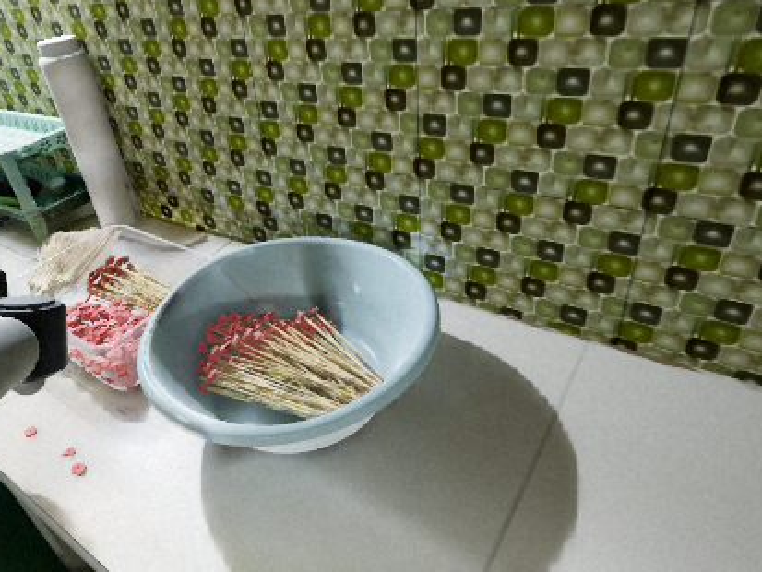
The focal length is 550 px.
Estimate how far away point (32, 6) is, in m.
0.989
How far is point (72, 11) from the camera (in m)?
0.929
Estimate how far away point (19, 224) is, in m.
1.198
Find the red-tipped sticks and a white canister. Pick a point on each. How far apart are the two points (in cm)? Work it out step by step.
Red-tipped sticks: at (270, 349), depth ≈ 68.6 cm
White canister: at (74, 117), depth ≈ 97.5 cm
Offset across the image ≈ 52.5 cm
Depth offset = 97.5 − 68.6 = 28.9 cm
Straight-line distance = √(offset across the image² + depth offset²) = √(52.5² + 28.9²) = 59.9 cm
